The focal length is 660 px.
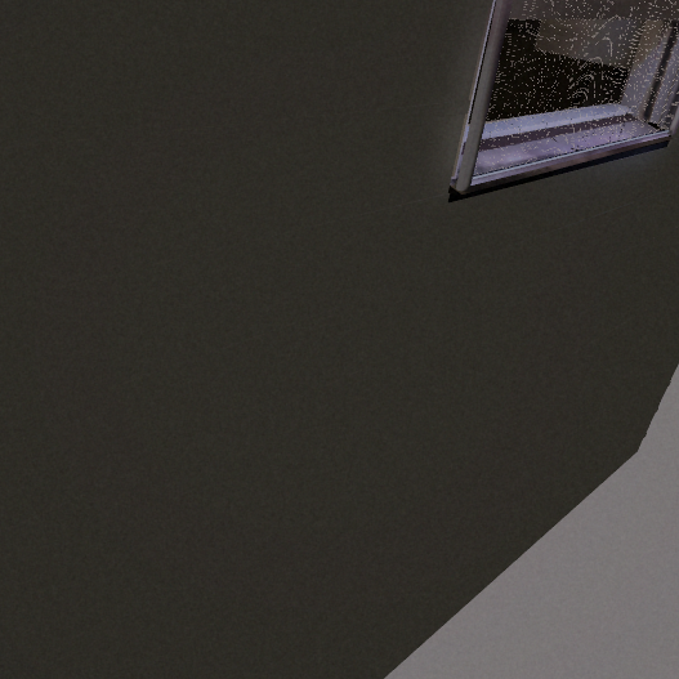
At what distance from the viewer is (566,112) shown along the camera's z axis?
157.0 centimetres

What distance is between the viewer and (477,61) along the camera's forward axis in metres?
1.009

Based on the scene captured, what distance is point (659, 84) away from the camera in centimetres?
168.1

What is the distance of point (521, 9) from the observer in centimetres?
114.7

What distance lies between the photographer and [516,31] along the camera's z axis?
298.2 cm

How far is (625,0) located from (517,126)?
337 millimetres

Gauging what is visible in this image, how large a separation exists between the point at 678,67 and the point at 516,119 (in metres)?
0.522

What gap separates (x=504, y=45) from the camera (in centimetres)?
303.9

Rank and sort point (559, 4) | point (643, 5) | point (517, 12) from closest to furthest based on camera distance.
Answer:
point (517, 12), point (559, 4), point (643, 5)

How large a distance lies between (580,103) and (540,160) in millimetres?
1798

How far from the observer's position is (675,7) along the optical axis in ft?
5.102

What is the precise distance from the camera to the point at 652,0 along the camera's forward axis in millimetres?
1462

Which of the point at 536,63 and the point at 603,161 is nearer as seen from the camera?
the point at 603,161

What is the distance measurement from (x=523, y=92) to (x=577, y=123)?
1.645 m

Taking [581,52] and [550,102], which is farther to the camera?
[550,102]

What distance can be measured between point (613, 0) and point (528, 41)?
175.2 centimetres

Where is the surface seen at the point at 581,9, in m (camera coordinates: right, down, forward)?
(0.462, -0.632, 1.279)

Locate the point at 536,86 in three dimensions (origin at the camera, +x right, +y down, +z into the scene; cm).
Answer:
(87.9, -113.5, 298.8)

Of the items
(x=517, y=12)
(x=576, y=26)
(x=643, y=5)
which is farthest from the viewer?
(x=576, y=26)

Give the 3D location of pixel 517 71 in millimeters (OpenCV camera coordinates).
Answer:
(808, -1226, 3041)

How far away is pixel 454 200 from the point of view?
1.143m

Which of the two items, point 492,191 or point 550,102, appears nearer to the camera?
point 492,191

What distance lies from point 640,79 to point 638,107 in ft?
0.224
